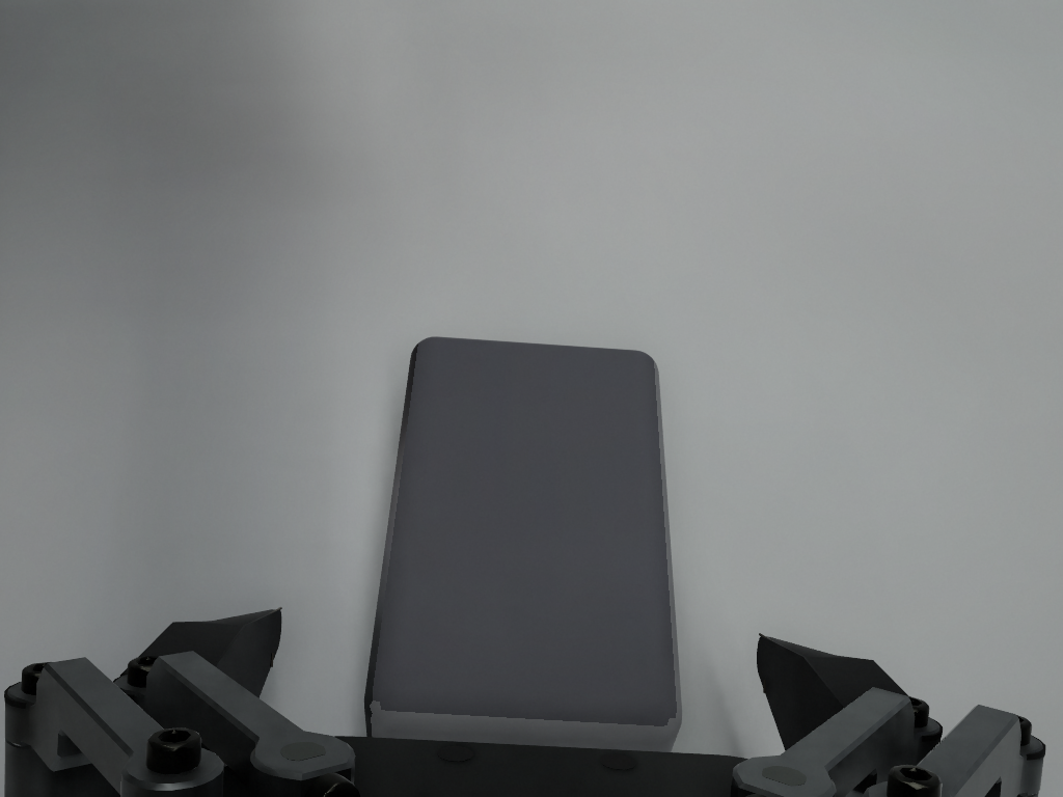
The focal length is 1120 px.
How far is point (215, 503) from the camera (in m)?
0.272
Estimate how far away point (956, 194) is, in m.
0.377
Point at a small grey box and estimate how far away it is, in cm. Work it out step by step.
Position in the image: (521, 538)
Edges: (386, 535), (671, 550)
Size in the image = √((671 - 386)² + (550 - 535)²) = 285 px
Actual size ≈ 5.9 cm
Depth = focal length × actual size / size in the image = 1120 × 5.9 / 285 = 23.2 cm
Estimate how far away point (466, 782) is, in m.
0.129
